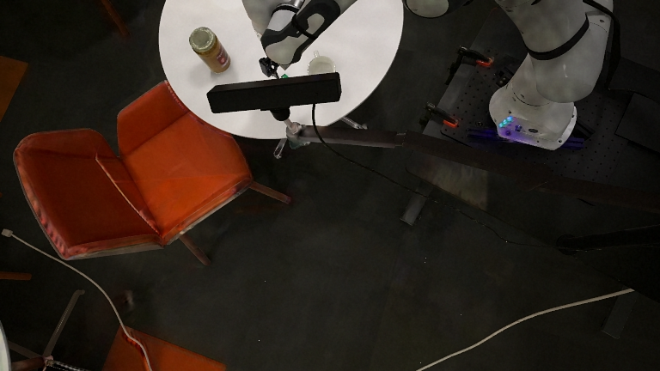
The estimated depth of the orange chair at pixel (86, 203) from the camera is 1.43 metres.
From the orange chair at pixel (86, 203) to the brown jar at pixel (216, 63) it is 0.69 metres.
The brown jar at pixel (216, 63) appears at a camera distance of 1.36 metres.
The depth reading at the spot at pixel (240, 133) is 1.37 metres.
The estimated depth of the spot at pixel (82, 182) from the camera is 1.49 metres.
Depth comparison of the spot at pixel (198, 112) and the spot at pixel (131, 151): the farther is the spot at pixel (131, 151).
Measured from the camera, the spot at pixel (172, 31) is 1.49 metres away.
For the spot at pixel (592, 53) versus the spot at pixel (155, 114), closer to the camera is the spot at pixel (592, 53).
